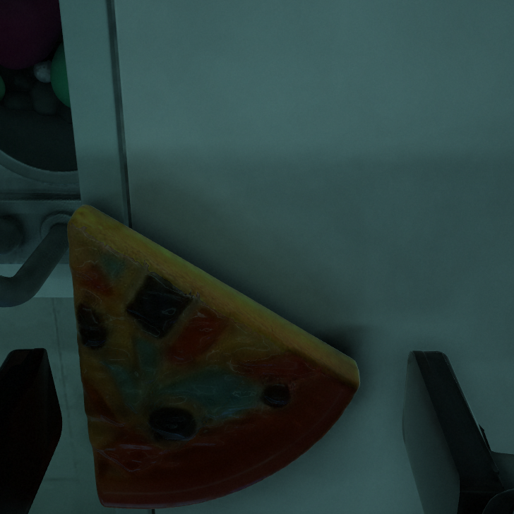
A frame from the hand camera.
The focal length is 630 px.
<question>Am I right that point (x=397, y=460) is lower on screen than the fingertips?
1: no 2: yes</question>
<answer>2</answer>
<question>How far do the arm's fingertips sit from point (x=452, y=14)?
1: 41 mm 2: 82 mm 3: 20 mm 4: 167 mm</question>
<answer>2</answer>
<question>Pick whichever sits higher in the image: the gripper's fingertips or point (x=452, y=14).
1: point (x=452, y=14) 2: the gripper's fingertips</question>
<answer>1</answer>
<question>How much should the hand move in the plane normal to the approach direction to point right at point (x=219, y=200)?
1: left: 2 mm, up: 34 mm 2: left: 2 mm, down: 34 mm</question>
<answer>1</answer>
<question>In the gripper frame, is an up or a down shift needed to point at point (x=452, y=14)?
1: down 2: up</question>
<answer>2</answer>
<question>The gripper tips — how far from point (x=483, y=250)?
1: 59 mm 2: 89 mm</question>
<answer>1</answer>
